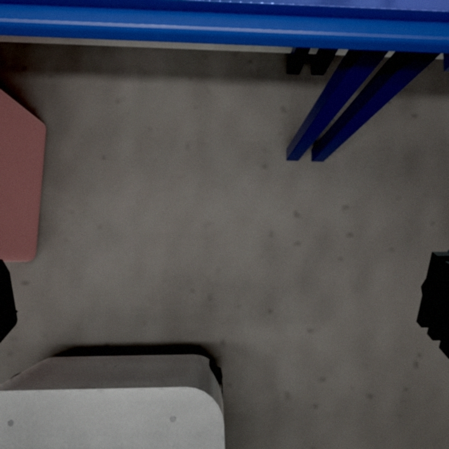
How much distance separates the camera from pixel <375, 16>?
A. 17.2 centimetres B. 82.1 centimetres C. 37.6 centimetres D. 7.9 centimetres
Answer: C
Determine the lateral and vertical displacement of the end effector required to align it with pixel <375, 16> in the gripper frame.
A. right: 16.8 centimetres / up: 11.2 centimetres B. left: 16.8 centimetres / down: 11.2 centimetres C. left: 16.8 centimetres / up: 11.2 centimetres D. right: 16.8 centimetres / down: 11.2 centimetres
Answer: A
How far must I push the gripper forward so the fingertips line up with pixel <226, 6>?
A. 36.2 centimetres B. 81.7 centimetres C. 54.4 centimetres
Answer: A
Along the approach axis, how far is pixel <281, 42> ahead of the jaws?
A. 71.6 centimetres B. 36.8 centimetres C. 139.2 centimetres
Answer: B
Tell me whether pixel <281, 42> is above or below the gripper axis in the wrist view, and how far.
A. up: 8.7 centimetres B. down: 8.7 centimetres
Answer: A
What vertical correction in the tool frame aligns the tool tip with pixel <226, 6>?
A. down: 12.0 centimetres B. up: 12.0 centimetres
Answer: B
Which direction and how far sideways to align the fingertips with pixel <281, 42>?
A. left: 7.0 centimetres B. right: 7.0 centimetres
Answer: B
